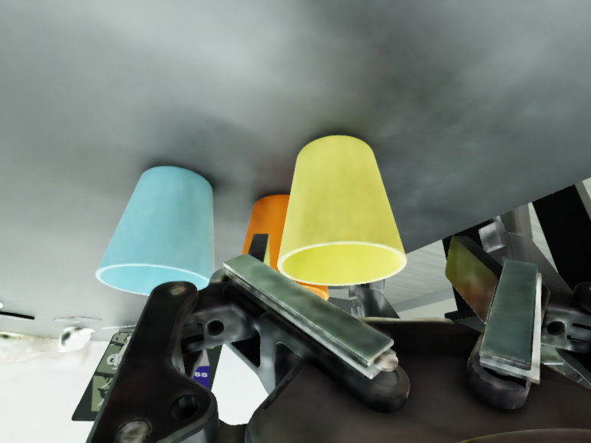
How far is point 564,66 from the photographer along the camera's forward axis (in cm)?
17.4

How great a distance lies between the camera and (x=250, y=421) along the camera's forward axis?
0.229ft

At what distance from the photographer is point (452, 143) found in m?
0.23

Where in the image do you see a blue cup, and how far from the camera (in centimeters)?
[148, 231], 21.8 centimeters

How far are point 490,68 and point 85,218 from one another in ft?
1.16

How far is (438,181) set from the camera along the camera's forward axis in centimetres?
27.0

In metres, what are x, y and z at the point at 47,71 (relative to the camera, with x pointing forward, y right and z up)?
(0.181, -0.132, 0.080)

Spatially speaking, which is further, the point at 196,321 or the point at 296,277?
the point at 296,277

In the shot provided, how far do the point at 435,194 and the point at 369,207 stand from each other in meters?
0.13

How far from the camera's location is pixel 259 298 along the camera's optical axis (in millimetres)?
97

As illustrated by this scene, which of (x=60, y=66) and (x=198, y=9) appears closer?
(x=198, y=9)

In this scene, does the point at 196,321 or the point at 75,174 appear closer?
the point at 196,321

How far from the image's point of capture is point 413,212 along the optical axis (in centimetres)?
31.6

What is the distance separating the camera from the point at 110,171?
0.26 metres

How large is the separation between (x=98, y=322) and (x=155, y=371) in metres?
0.88

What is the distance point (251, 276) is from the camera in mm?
101

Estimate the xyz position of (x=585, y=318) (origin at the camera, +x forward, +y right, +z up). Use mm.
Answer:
(109, 95, -32)

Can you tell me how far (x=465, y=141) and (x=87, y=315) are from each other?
81.1cm
